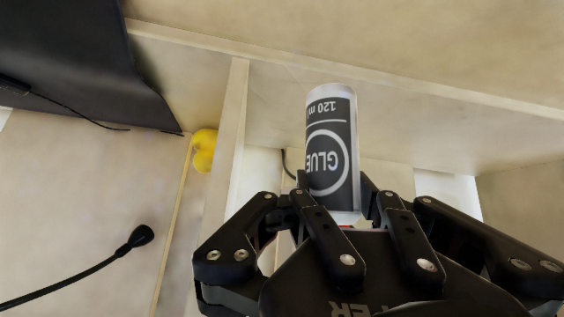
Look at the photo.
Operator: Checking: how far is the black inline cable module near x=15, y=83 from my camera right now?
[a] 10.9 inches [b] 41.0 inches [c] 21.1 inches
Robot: a
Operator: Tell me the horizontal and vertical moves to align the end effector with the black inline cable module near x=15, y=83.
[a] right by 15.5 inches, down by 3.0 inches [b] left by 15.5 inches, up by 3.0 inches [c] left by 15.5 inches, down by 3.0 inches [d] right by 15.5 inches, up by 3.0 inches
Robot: b
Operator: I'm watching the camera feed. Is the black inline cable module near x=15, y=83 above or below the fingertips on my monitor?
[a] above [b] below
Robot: a
